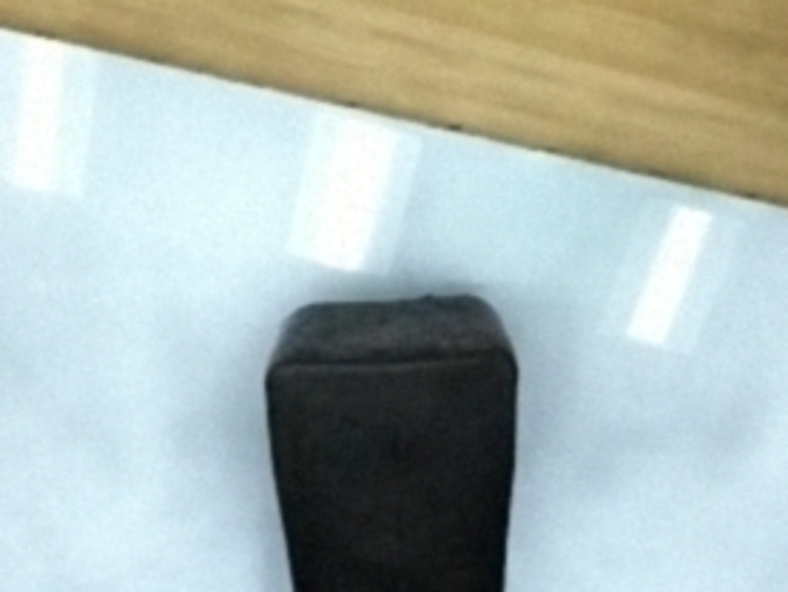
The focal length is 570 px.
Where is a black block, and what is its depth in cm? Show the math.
Location: (422, 564)
Edges: (285, 542), (506, 542)
Apparent size = 506 − 285 = 221 px
Physical size ≈ 4.5 cm
Depth = focal length × physical size / apparent size = 570 × 4.5 / 221 = 11.6 cm
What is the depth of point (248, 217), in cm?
12.9
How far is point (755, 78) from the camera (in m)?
0.128
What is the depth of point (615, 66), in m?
0.127
